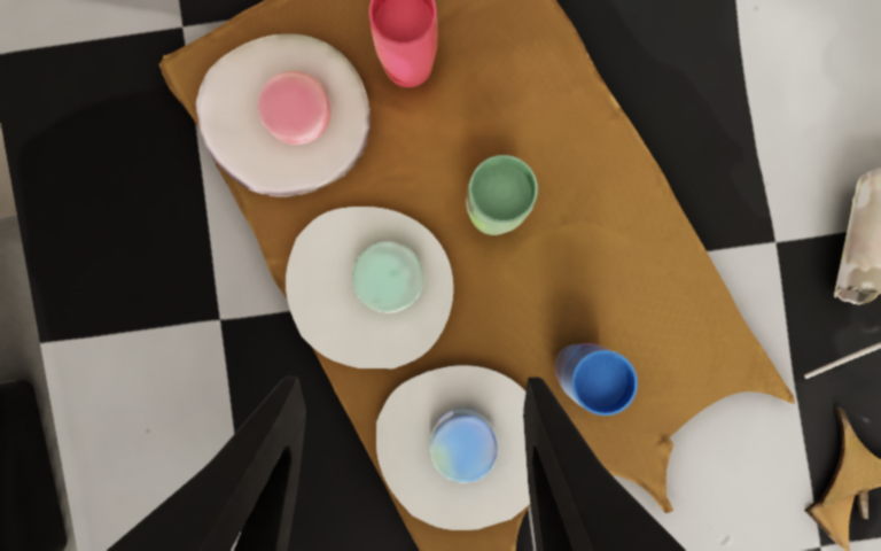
[request] Looking at the picture, what's the actual width of the blue cylindrical container at (601, 388) (cm)? Leave out the unit.
[reply] 2
[request] is the green container at (508, 186) over 1 centimetre wide
[reply] yes
[request] i need the depth for the blue cylindrical container at (601, 388)
In cm, please. Leave out the unit.
[reply] 21
